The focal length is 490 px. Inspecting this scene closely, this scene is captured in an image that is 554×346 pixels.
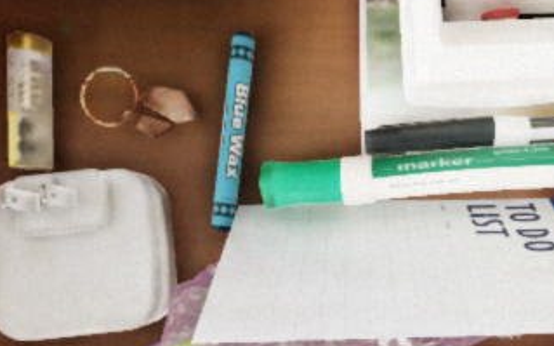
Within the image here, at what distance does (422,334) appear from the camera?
0.411 ft

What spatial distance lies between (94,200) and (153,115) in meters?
0.044

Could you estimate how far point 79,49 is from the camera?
0.710ft

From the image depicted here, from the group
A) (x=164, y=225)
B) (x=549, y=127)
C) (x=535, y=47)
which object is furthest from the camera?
(x=164, y=225)

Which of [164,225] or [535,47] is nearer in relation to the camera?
[535,47]

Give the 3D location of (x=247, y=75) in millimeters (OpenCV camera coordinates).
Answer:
(-9, -36, 196)

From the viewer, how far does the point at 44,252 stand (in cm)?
18.5

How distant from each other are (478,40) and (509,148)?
4.2 cm

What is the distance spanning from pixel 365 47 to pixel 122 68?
9.6 centimetres

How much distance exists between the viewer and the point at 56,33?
219 mm

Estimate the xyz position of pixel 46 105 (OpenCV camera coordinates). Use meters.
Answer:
(-0.084, -0.024, 0.206)

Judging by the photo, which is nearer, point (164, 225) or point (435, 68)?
point (435, 68)

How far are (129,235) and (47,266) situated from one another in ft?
0.099

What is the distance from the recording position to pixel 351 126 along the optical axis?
0.634 ft

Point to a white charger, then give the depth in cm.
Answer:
(112, 268), 18.1 cm

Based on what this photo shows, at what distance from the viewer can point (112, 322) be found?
0.581 ft

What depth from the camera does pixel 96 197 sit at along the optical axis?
181 millimetres

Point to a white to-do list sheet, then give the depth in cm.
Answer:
(540, 254), 14.7 cm

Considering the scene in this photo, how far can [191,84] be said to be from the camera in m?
0.207

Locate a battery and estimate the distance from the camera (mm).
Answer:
(33, 99), 203 mm
